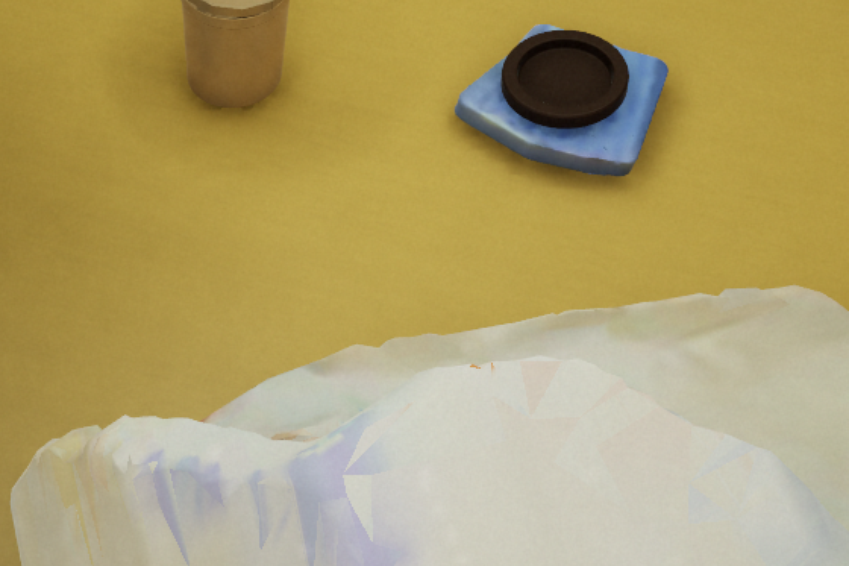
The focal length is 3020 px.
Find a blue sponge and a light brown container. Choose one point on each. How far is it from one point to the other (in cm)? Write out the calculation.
Blue sponge: at (634, 119), depth ≈ 109.2 cm
Light brown container: at (247, 41), depth ≈ 107.9 cm
Difference in the image plane ≈ 14.2 cm
Depth difference = 109.2 − 107.9 = 1.3 cm
Total distance = √(difference in the image plane² + depth difference²) = √(14.2² + 1.3²) = 14.3 cm
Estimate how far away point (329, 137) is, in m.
1.099
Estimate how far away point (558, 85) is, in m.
1.098
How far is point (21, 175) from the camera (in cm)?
108.2
